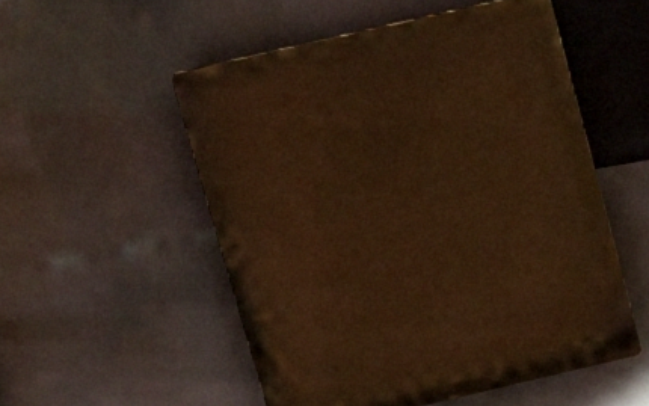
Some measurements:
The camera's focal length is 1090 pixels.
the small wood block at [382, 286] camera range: 12.9 centimeters.
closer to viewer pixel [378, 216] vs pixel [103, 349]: Pixel [378, 216].
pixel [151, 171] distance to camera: 14.5 centimeters.
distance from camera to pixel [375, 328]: 13.0 centimeters.
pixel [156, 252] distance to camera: 14.8 centimeters.
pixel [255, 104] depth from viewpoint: 12.5 centimeters.
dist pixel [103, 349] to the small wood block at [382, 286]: 4.5 centimeters.
